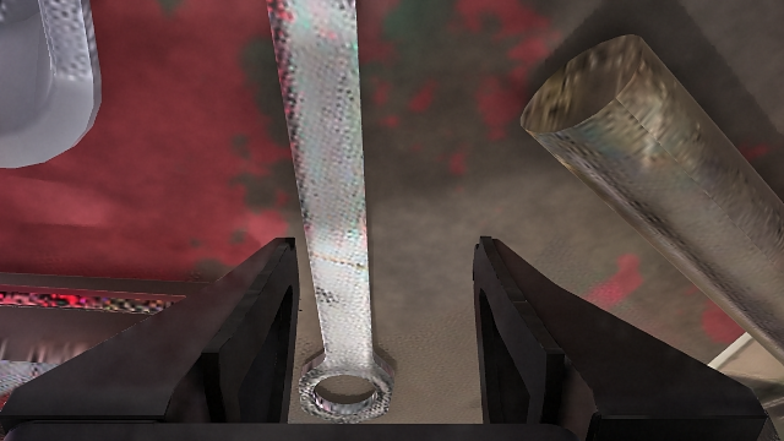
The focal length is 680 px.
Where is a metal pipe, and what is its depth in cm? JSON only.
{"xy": [668, 153], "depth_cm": 19.8}
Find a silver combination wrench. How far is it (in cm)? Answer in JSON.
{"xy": [339, 234], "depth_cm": 25.1}
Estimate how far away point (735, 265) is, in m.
0.23
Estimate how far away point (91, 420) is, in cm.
8.2
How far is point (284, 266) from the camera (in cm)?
14.1
